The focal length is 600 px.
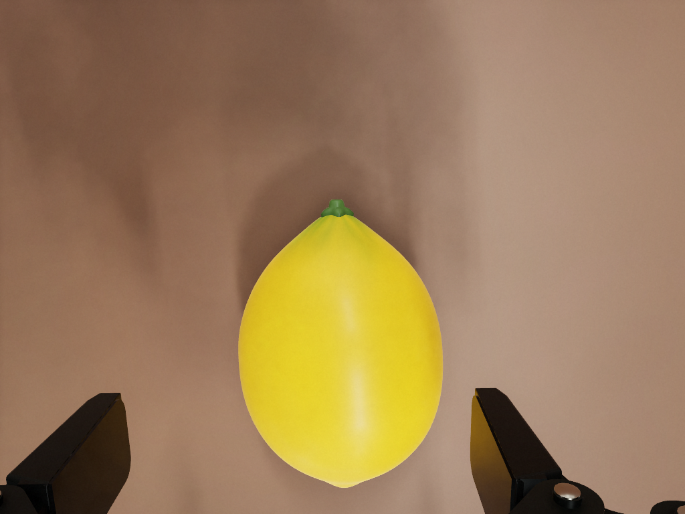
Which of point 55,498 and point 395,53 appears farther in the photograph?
point 395,53

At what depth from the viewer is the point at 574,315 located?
228 millimetres

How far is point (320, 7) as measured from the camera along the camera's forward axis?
205mm

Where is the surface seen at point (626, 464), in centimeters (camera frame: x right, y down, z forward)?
(11.3, 8.3, 24.1)

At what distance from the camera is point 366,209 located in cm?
22.0

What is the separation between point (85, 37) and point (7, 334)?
0.117 m

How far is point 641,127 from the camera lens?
0.211m

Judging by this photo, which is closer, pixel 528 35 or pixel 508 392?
pixel 528 35

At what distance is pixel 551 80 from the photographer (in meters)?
0.208

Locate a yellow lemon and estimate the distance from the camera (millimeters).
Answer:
(332, 365), 168 millimeters

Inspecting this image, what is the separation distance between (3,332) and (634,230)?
0.242 meters

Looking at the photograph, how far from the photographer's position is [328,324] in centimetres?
16.9

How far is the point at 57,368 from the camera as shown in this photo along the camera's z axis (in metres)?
0.239

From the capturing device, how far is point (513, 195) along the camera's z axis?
0.714ft

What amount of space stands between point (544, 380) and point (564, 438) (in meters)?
0.027

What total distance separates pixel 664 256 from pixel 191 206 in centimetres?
17.4

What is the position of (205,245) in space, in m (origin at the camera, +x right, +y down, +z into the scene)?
(-0.051, -0.004, 0.225)

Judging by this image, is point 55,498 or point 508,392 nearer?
point 55,498
